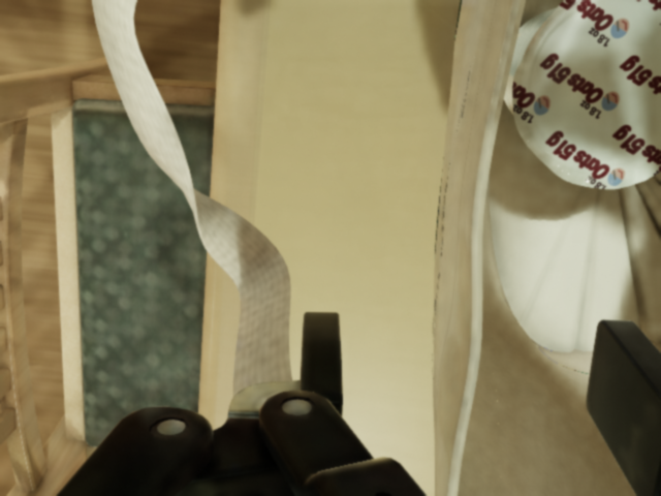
camera depth of the surface at (364, 181): 48 cm
distance camera to the surface at (523, 61): 37 cm
the surface at (290, 16) range from camera: 45 cm
